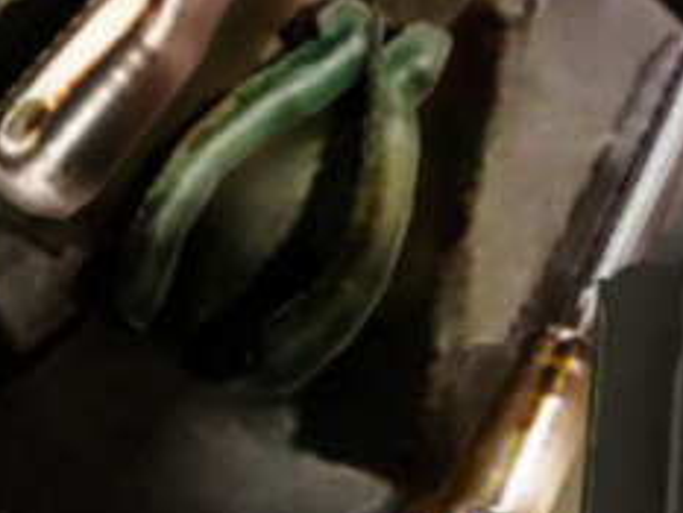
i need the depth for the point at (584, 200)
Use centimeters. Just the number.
57.9
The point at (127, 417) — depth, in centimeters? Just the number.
56.2
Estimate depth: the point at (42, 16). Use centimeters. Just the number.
60.9
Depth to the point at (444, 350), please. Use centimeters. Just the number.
56.5
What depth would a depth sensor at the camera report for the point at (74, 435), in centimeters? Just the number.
56.1
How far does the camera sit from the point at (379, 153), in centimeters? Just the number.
56.9
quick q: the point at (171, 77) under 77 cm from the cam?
Yes.
